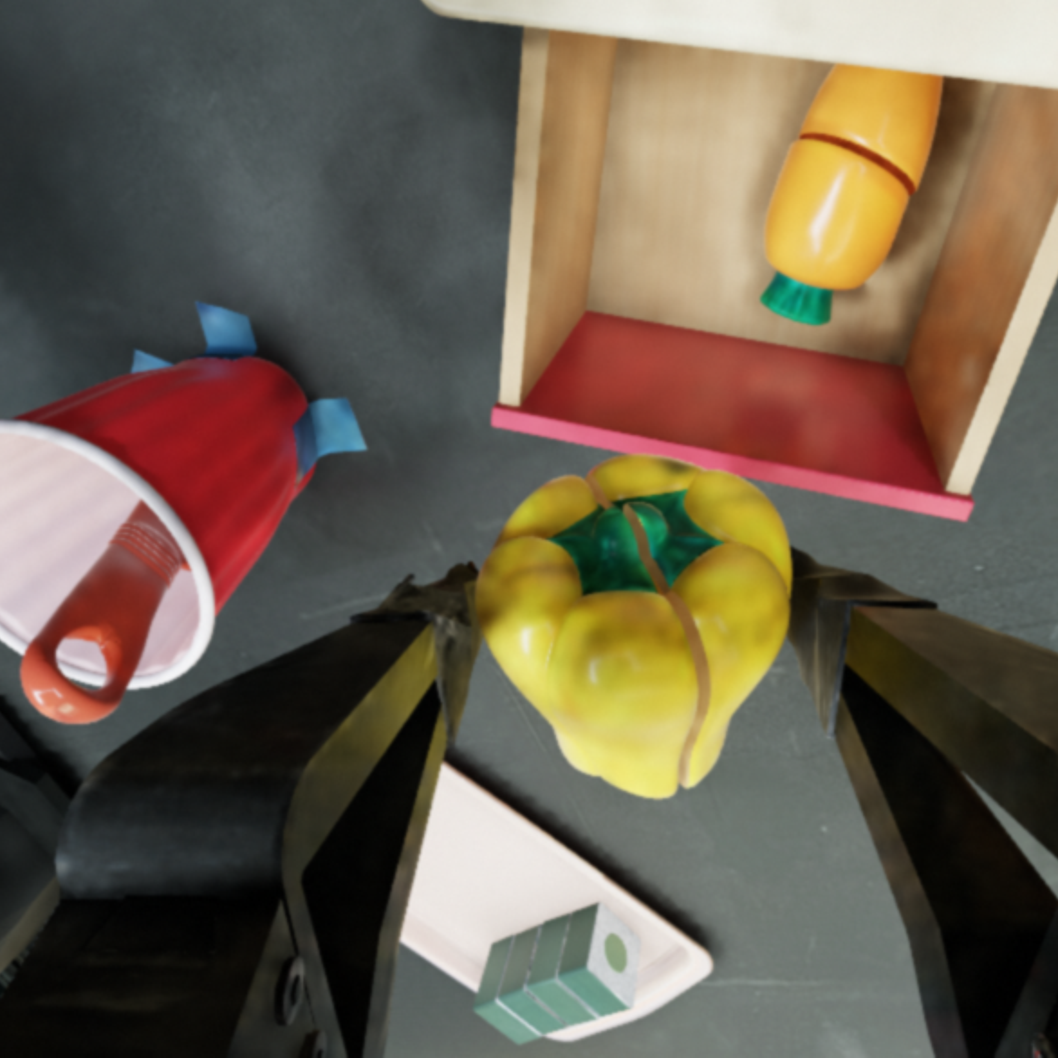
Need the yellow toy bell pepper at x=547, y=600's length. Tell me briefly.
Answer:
Roughly 59 mm at its longest.
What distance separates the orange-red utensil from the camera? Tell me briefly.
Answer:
The orange-red utensil sits about 213 mm away.
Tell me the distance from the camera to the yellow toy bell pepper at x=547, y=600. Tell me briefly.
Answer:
Depth: 124 mm.
